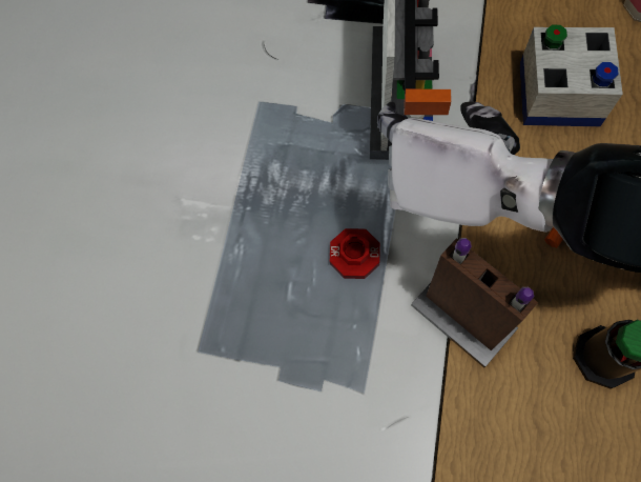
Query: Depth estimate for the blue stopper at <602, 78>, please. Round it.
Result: approx. 67 centimetres
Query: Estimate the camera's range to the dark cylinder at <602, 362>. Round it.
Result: approx. 60 centimetres
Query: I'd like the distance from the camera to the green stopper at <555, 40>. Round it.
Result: approx. 69 centimetres
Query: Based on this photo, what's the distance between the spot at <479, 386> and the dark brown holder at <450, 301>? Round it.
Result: approx. 10 centimetres
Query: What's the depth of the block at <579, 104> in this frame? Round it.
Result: approx. 70 centimetres
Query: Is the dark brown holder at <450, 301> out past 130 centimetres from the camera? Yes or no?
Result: no
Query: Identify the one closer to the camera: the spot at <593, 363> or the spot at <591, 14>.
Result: the spot at <593, 363>
